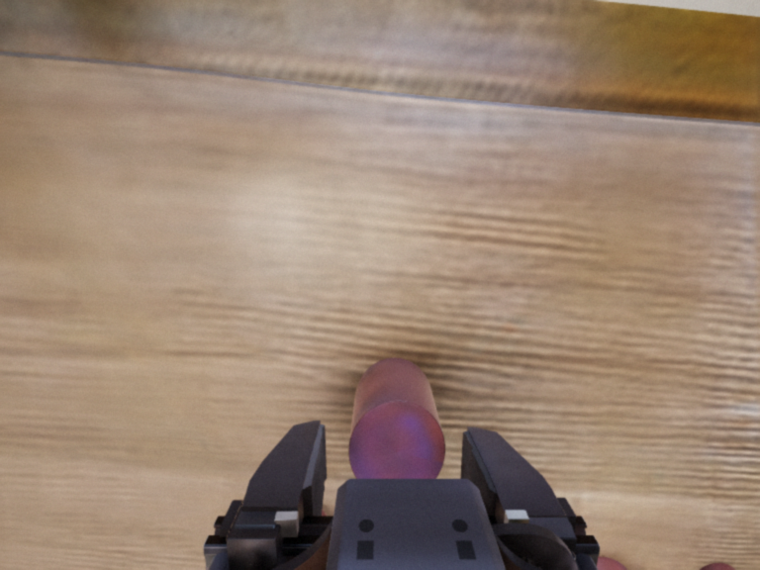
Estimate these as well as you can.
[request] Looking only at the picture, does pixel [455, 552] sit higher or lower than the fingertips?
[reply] In the picture, pixel [455, 552] appears lower than the fingertips.
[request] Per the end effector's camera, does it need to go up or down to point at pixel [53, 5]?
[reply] Needs to go up.
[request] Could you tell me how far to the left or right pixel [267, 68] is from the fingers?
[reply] Something like 4.7cm to the left.
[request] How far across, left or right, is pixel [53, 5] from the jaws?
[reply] Estimate: 12.4cm to the left.
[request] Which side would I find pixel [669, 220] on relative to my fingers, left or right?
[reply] Hmm, right.
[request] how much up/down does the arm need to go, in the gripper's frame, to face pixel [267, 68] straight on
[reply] 13.8cm up relative to the gripper axis.
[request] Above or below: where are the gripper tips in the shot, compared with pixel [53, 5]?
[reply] The gripper tips appear below pixel [53, 5] in the shot.
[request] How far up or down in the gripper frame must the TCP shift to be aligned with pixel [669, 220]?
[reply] 8.1cm up.
